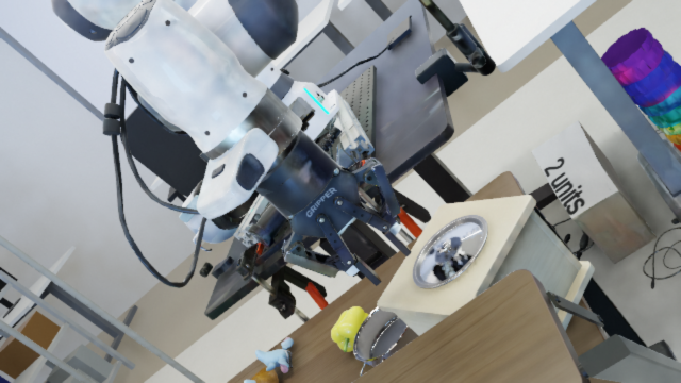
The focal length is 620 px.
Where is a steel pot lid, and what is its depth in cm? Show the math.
Location: (447, 246)
Edge pixels: (417, 285), (484, 218)
Size in the image = sqrt((484 - 417)^2 + (285 - 218)^2) = 95 px
Physical size ≈ 9.8 cm
Depth = focal length * physical size / size in the image = 620 * 9.8 / 95 = 64.0 cm
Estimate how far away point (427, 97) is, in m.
1.150
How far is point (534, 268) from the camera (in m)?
0.616
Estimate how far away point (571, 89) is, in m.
2.405
